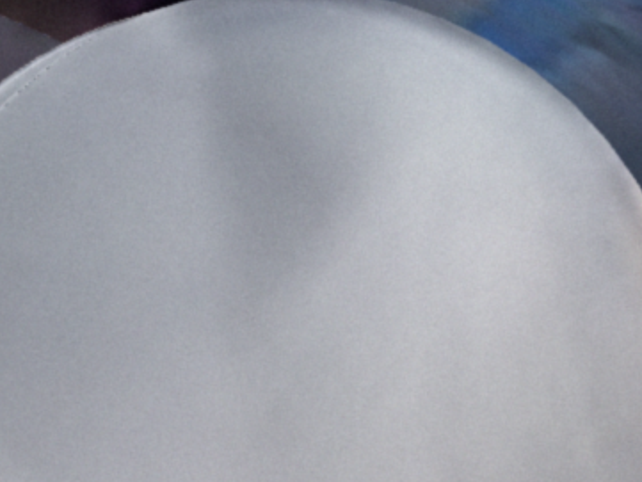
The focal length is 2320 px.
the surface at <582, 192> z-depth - 0.449 m
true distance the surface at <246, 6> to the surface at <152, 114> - 0.028 m
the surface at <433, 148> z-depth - 0.448 m
